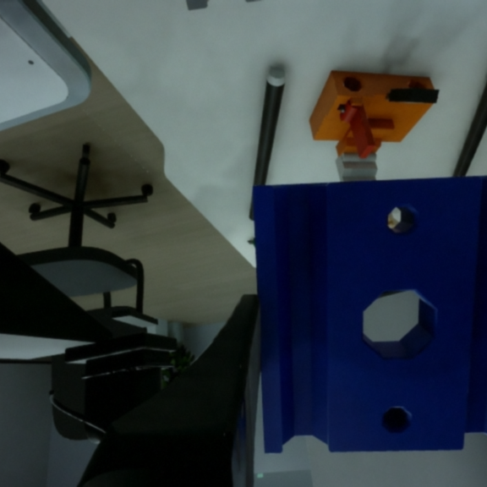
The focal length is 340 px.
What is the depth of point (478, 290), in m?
0.112
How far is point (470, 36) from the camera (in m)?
0.264
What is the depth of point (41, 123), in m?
1.256
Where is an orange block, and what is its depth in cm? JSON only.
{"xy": [351, 102], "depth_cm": 26.9}
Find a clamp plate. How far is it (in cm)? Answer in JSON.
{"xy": [326, 292], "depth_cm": 10.7}
